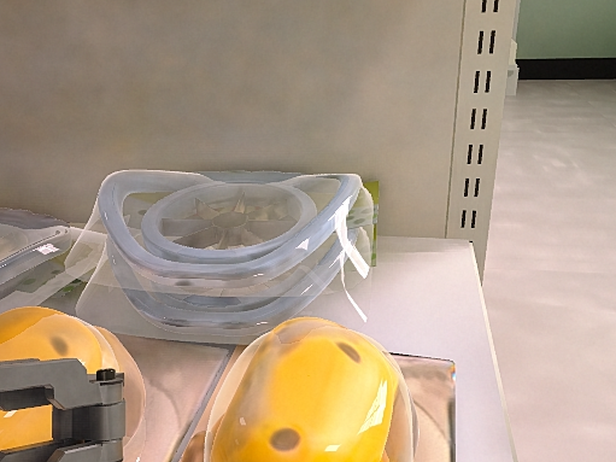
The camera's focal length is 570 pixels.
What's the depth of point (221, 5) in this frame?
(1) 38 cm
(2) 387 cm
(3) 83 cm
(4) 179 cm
1
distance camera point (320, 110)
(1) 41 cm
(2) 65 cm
1
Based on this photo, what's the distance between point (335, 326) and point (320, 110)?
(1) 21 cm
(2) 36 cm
1
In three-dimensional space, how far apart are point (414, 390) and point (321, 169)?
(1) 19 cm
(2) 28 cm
1
